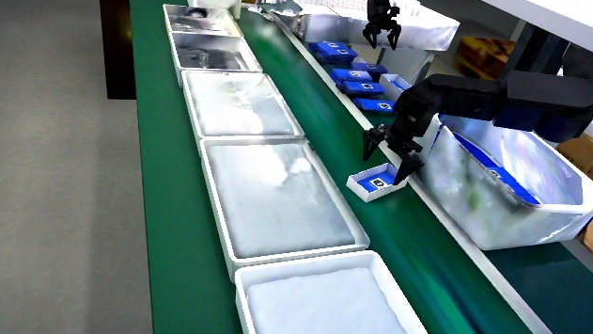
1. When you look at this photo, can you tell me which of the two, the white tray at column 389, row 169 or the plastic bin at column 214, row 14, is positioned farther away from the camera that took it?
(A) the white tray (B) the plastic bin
(B)
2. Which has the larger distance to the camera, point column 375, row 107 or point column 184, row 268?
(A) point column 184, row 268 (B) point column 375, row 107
(B)
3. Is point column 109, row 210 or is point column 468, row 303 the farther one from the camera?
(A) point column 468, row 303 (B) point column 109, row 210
(B)
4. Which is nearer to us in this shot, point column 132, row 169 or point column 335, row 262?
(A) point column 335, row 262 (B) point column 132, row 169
(A)
